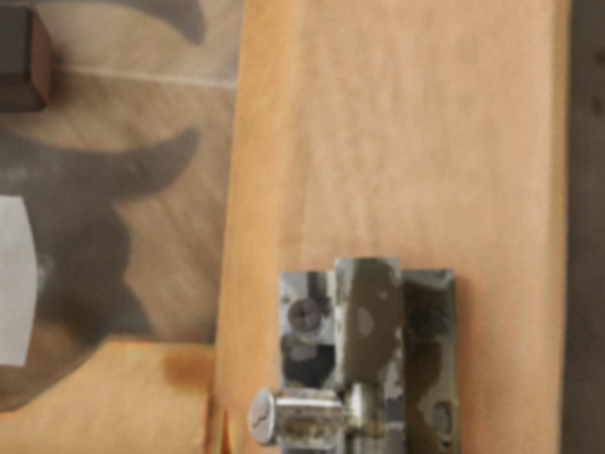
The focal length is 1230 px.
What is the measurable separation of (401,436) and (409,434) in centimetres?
1.1

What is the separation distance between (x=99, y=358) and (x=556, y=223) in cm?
9.3

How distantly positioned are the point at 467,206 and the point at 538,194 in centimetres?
1.4

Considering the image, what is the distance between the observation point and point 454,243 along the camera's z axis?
0.773 ft

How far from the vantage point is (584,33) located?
0.912ft

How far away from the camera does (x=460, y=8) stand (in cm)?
24.8

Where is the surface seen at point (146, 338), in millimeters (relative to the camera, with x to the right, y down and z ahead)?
(-34, 24, 264)

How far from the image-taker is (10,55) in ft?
0.85

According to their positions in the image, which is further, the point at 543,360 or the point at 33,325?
the point at 33,325

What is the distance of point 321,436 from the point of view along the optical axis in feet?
0.69

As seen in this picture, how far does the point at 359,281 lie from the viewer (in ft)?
0.72

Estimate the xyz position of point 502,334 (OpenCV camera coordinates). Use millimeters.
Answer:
(38, 20, 231)

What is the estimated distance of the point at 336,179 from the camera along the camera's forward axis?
9.44 inches

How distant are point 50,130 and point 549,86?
110 millimetres

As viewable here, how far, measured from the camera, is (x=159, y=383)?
9.42 inches

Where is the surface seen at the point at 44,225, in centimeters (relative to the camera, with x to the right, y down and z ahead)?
(-5.7, 0.0, 27.2)

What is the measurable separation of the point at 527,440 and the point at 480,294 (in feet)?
0.10

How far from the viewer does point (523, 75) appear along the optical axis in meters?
0.24

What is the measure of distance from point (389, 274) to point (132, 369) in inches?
2.22
